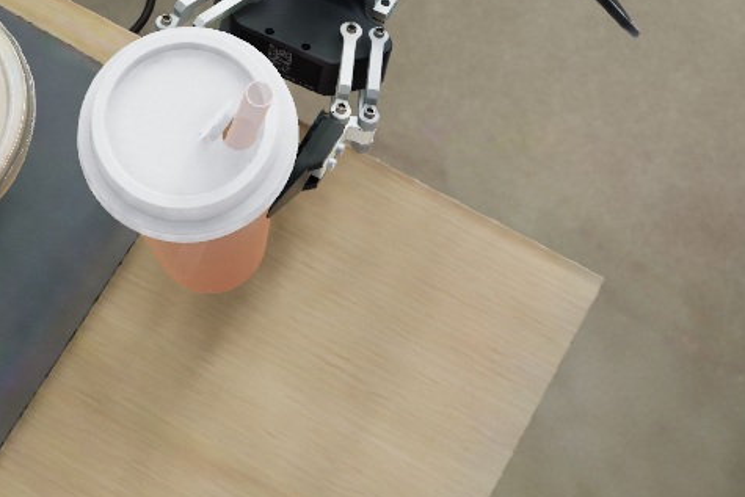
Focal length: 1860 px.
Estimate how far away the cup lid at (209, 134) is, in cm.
77.1
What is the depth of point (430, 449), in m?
0.915
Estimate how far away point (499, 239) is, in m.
0.947
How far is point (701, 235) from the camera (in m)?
1.707
